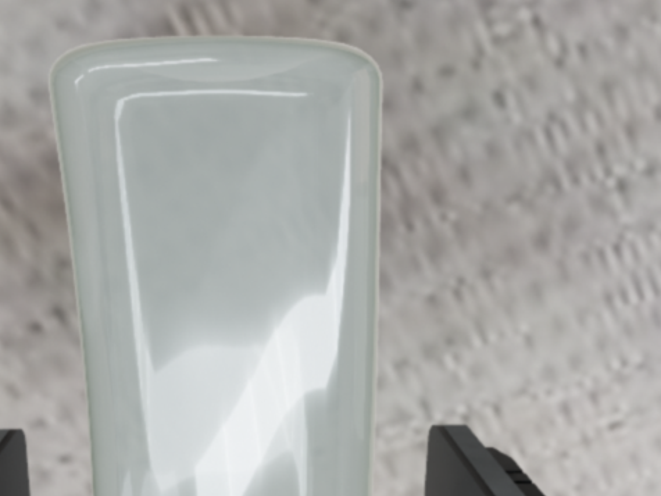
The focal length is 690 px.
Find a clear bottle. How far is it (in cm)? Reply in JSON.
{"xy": [270, 141], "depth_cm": 10.8}
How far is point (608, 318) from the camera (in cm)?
18.2
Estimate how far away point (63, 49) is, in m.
0.160
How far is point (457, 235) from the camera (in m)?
0.175
